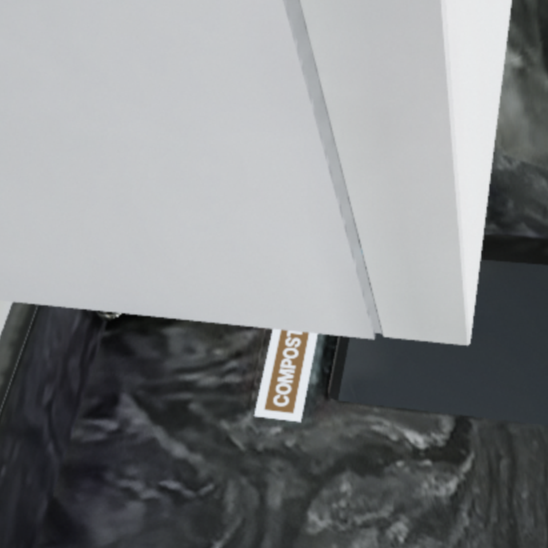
1. What's the spatial distance between the wall cupboard at (x=438, y=22) and the surface at (x=55, y=207) (inches)? Round it. Tell me briefly.
4 inches or so.
2. what is distance of the wall cupboard at (x=438, y=22) to the camera
[inches] Round it. Tell me briefly.
About 5 inches.
3. Give the depth of the surface at (x=223, y=498) relative to the camera. [inches] Round it. Tell me briefly.
Somewhere near 27 inches.
4. Tell me the distance from the camera to the surface at (x=190, y=439). [inches] Round it. Tell me briefly.
28 inches.
5. Quick one: depth of the surface at (x=259, y=343) (inches)? Round it. Answer in a sentence.
The camera is 29 inches from the surface at (x=259, y=343).
6. Seen from the camera, which is farther off, the surface at (x=124, y=522) or the surface at (x=419, y=327)? Tell me briefly.
Farther: the surface at (x=124, y=522)
